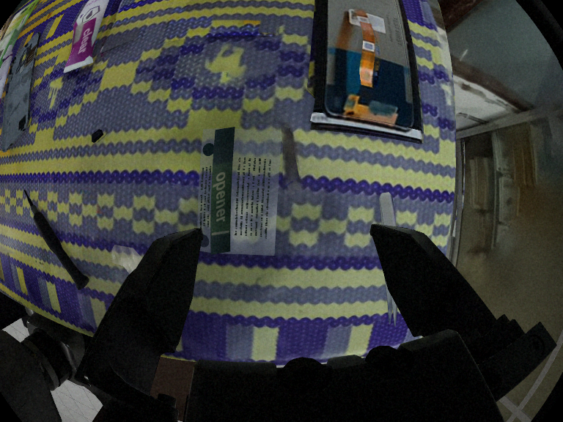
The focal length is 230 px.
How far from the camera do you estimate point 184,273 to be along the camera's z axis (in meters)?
0.076

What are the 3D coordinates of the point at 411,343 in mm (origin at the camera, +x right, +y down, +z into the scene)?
(17, 17, 23)

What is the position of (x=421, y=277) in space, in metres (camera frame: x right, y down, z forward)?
(0.046, 0.022, 0.063)

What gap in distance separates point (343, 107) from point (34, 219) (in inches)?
11.49

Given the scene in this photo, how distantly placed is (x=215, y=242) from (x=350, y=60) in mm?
167

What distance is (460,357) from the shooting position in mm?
18

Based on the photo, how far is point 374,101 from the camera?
5.80 inches

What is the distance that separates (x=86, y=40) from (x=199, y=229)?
0.231 metres

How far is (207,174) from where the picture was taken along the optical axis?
0.149 m

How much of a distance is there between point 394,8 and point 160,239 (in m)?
0.261

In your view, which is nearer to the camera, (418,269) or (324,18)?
(418,269)

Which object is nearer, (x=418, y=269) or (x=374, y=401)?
(x=374, y=401)

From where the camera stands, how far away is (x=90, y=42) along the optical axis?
12.2cm

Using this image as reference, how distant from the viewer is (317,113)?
145mm

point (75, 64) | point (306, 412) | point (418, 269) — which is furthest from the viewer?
point (75, 64)

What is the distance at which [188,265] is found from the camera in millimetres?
81

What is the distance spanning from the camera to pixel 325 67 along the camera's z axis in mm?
143
